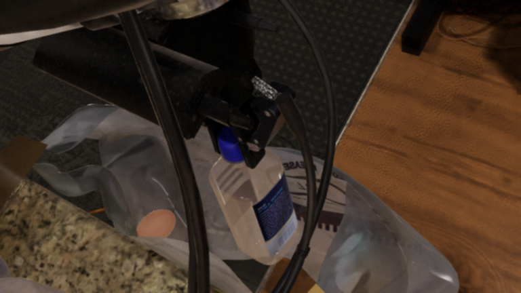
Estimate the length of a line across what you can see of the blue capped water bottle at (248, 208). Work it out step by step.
Real size ≈ 7.0 cm
Edge pixels: (224, 216), (290, 196)
Size in the image = √((290 − 224)² + (216 − 196)²) = 69 px
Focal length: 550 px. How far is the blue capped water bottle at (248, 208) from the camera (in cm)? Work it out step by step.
Distance = focal length × real size ÷ size in the image = 550 × 7.0 ÷ 69 = 55.8 cm
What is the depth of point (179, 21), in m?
0.364
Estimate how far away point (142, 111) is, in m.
0.320
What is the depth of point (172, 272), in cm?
41.9
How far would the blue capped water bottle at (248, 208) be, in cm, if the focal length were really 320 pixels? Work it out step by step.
Distance = focal length × real size ÷ size in the image = 320 × 7.0 ÷ 69 = 32.5 cm
